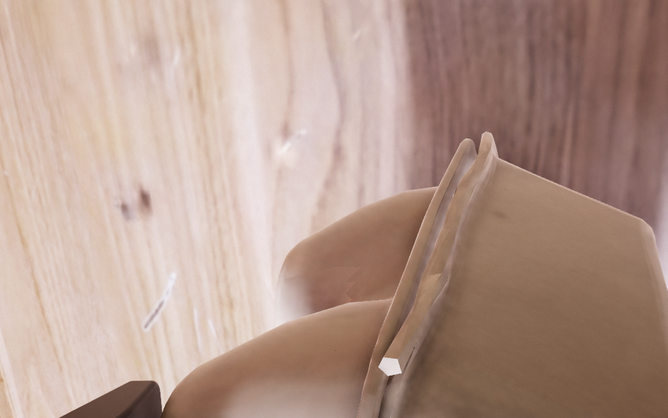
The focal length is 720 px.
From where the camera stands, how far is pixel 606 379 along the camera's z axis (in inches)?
3.26

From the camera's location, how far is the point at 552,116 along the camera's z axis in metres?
0.20

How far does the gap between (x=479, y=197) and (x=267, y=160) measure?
14.2 centimetres

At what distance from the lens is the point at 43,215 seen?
32.4 centimetres

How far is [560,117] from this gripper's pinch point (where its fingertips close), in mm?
119

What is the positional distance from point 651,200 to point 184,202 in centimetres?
16.7

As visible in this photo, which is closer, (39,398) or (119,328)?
(119,328)

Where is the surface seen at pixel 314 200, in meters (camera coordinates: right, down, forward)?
(-0.007, -0.003, 0.250)

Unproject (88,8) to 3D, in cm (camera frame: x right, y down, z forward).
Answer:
(-9.2, -7.5, 26.9)

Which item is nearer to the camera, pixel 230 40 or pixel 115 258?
pixel 230 40

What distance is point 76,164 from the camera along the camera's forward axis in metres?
0.30

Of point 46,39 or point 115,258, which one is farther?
point 115,258

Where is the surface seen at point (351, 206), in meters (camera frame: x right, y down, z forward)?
(0.006, -0.001, 0.243)

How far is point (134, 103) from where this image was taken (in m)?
0.27

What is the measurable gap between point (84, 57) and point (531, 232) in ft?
0.71

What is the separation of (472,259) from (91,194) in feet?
0.78

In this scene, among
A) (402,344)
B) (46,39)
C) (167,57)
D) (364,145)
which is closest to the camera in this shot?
(402,344)

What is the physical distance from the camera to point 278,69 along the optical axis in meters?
0.24

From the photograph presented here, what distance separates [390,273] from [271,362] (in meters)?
0.04

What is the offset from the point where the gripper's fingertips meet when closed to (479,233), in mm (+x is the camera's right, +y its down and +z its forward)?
(10, -26, 1)

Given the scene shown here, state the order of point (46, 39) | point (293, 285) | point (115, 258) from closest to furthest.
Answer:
point (293, 285), point (46, 39), point (115, 258)

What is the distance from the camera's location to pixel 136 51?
26.5cm

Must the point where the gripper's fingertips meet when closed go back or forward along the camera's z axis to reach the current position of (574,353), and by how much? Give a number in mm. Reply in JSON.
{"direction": "back", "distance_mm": 21}

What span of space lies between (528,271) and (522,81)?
11.2 cm

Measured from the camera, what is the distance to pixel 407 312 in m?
0.08

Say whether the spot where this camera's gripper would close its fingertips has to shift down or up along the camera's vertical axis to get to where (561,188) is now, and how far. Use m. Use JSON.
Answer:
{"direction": "up", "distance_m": 0.034}

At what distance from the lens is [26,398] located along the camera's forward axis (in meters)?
0.38
